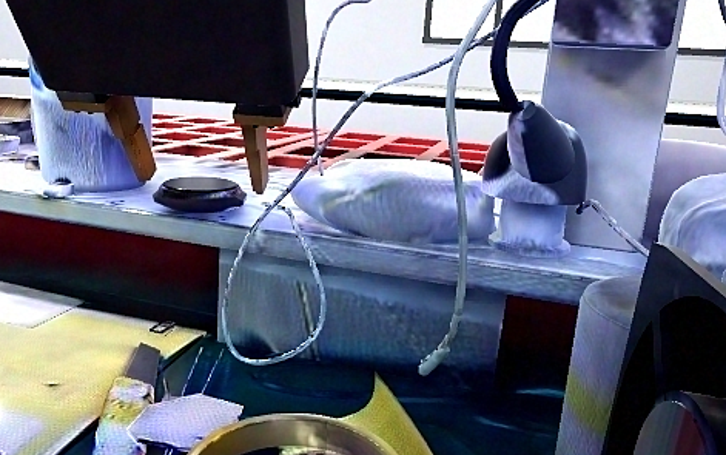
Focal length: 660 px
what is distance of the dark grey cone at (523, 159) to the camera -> The dark grey cone at (523, 159) sits about 30.5cm away.
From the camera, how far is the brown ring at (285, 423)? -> 28.5cm or so.
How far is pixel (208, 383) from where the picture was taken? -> 33.0cm, roughly.
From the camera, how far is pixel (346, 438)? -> Pixel (346, 438) sits about 28.2cm away.
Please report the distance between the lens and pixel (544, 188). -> 31.7cm.
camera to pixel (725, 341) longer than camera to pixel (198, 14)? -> no
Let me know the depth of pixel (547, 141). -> It's about 29.6cm away.
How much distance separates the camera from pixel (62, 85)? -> Close to 33.6cm.
